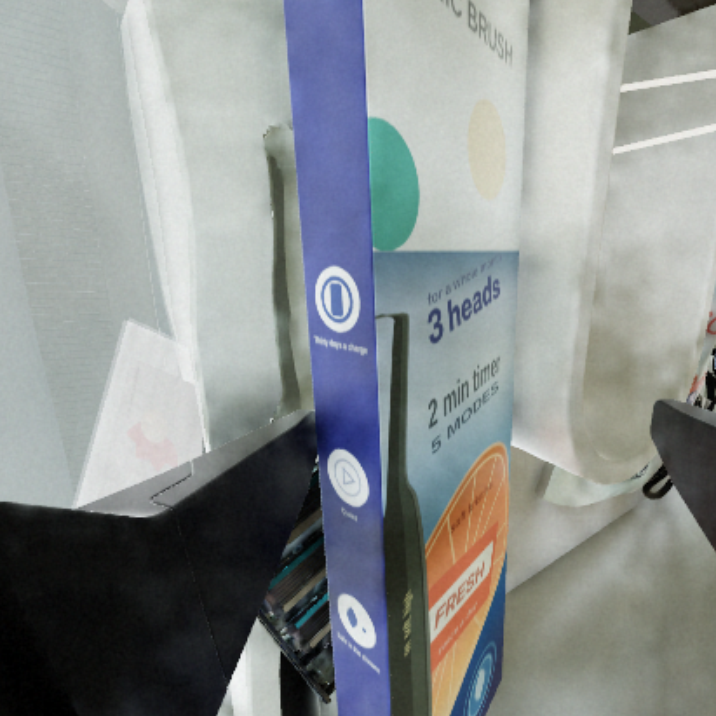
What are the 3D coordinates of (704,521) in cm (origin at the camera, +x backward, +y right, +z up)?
(-7.8, 7.2, -3.4)

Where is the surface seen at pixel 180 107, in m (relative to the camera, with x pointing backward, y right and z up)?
(-0.108, -0.037, 0.056)

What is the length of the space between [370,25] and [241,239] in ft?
0.192

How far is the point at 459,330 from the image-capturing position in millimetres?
118

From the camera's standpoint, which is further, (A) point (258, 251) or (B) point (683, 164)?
(B) point (683, 164)

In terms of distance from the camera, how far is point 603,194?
0.126 m

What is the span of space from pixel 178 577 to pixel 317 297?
0.059m

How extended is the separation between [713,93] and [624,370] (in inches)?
5.35

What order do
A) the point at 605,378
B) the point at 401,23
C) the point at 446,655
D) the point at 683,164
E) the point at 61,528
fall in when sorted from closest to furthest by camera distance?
the point at 61,528, the point at 401,23, the point at 446,655, the point at 683,164, the point at 605,378

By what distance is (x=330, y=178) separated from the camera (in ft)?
0.299

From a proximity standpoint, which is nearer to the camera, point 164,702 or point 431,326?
point 164,702

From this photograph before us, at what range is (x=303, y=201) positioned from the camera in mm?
99

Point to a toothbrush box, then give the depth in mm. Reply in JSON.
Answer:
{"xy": [417, 490], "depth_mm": 110}

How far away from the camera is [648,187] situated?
0.200 m

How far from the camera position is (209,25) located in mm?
108

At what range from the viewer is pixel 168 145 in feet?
0.387

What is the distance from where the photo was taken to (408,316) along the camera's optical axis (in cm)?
9.8

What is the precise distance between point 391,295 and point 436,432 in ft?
0.141
